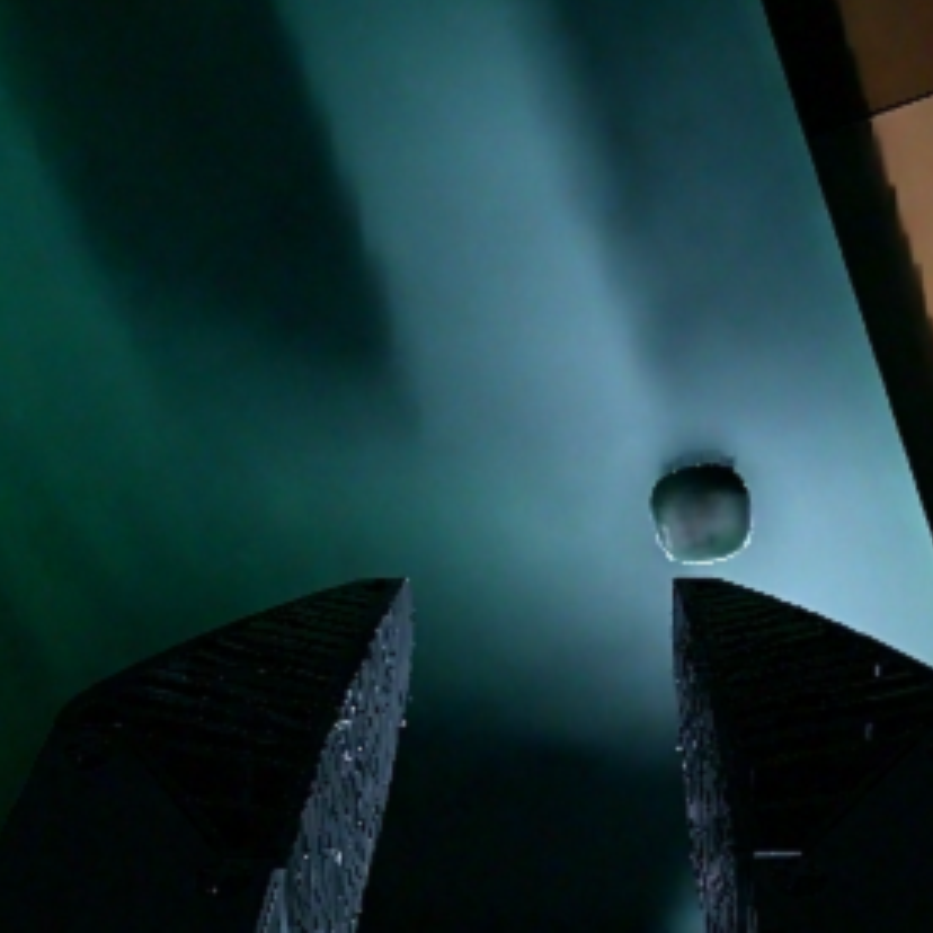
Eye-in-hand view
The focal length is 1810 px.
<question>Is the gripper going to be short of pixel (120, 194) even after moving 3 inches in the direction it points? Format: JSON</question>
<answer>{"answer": false}</answer>
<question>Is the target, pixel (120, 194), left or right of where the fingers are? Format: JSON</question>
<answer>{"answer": "left"}</answer>
